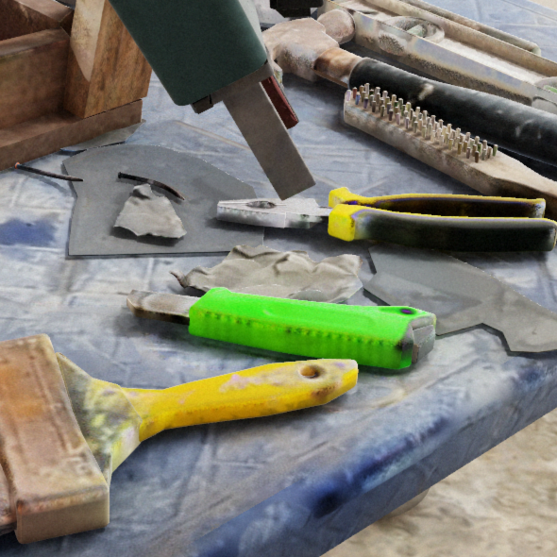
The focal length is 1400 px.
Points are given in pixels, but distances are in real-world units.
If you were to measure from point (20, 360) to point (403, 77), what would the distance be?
39.3 centimetres

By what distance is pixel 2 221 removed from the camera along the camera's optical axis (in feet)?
2.598

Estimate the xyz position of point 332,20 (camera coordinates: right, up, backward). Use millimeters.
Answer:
(40, 189, -1021)

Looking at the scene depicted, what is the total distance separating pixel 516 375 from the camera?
696 mm

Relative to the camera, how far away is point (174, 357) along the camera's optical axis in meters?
0.689

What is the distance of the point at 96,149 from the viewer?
2.849ft

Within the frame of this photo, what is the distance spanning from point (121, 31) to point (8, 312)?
0.220 meters

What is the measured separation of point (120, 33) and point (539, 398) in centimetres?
34.0

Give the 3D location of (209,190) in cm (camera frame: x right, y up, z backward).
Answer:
(-4.1, 5.2, -83.3)

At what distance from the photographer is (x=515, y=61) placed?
0.998m

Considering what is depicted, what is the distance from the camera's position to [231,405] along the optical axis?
0.635 meters

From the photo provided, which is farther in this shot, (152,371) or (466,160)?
(466,160)

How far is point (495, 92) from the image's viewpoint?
96.6cm

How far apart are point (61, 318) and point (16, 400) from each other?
4.00 inches

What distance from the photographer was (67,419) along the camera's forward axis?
1.991 feet

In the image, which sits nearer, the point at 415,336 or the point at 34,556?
the point at 34,556

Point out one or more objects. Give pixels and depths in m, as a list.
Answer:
- wooden wire brush (498, 169): 0.852 m
- dark grey irregular sheet (518, 318): 0.732 m
- yellow handled paint brush (27, 454): 0.585 m
- green utility knife (334, 337): 0.685 m
- small grey-beige fragment (158, 217): 0.796 m

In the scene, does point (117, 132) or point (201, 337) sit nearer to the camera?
point (201, 337)
